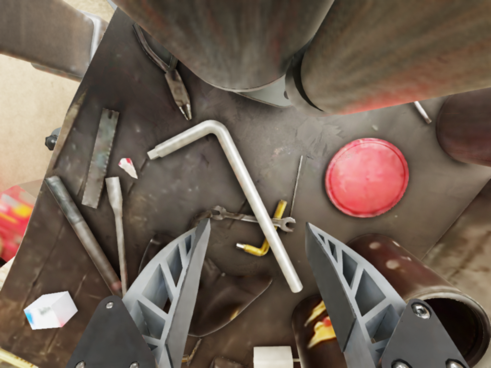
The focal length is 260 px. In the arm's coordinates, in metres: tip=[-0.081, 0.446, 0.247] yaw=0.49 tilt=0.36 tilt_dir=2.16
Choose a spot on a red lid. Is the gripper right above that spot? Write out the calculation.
Red lid: pixel (355, 177)
Going straight down, the gripper lands at: (256, 172)
Offset right in the picture ≈ 0.135 m
Offset up in the picture ≈ -0.004 m
Picture right, in the arm's axes = (cos(yaw), sin(yaw)) = (cos(0.49), sin(0.49)) = (0.882, 0.471)
Picture up, in the arm's axes = (-sin(yaw), cos(yaw)) = (-0.471, 0.882)
Move = offset right * picture right + offset up * picture up = 0.135 * (0.882, 0.471) + (-0.004) * (-0.471, 0.882) = (0.121, 0.060) m
New position = tip + move = (-0.081, 0.446) + (0.121, 0.060) = (0.040, 0.506) m
Distance to move = sqrt(0.121^2 + 0.060^2) = 0.135 m
Lined up (within 0.02 m)? 0.135 >= 0.02, so no
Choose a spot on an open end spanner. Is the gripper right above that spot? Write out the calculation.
Open end spanner: pixel (221, 210)
Going straight down, the gripper lands at: (256, 172)
Offset right in the picture ≈ -0.050 m
Offset up in the picture ≈ -0.053 m
Picture right, in the arm's axes = (cos(yaw), sin(yaw)) = (cos(0.49), sin(0.49)) = (0.882, 0.471)
Picture up, in the arm's axes = (-sin(yaw), cos(yaw)) = (-0.471, 0.882)
Move = offset right * picture right + offset up * picture up = -0.050 * (0.882, 0.471) + (-0.053) * (-0.471, 0.882) = (-0.019, -0.070) m
New position = tip + move = (-0.081, 0.446) + (-0.019, -0.070) = (-0.100, 0.376) m
Distance to move = sqrt((-0.019)^2 + (-0.070)^2) = 0.073 m
Lined up (within 0.02 m)? 0.073 >= 0.02, so no
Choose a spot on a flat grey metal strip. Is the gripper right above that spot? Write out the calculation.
Flat grey metal strip: pixel (102, 143)
Going straight down, the gripper lands at: (256, 172)
Offset right in the picture ≈ -0.215 m
Offset up in the picture ≈ 0.043 m
Picture right, in the arm's axes = (cos(yaw), sin(yaw)) = (cos(0.49), sin(0.49)) = (0.882, 0.471)
Picture up, in the arm's axes = (-sin(yaw), cos(yaw)) = (-0.471, 0.882)
Move = offset right * picture right + offset up * picture up = -0.215 * (0.882, 0.471) + 0.043 * (-0.471, 0.882) = (-0.210, -0.063) m
New position = tip + move = (-0.081, 0.446) + (-0.210, -0.063) = (-0.291, 0.383) m
Distance to move = sqrt((-0.210)^2 + (-0.063)^2) = 0.219 m
Lined up (within 0.02 m)? 0.219 >= 0.02, so no
